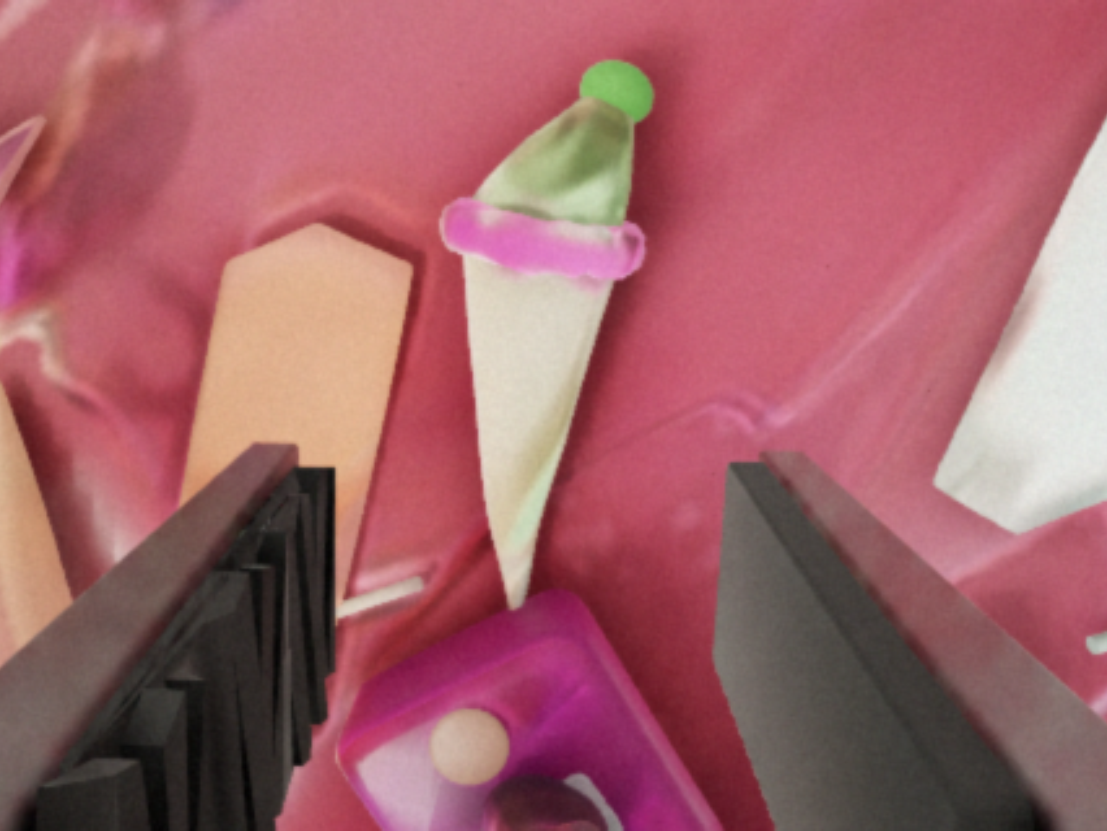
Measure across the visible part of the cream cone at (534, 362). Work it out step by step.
Real size ~ 10.2 cm
Edge pixels: (522, 602), (547, 125)
Size in the image = sqrt((547 - 522)**2 + (602 - 125)**2) = 478 px
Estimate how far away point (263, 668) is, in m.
0.06
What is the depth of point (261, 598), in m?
0.06
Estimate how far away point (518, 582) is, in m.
0.22
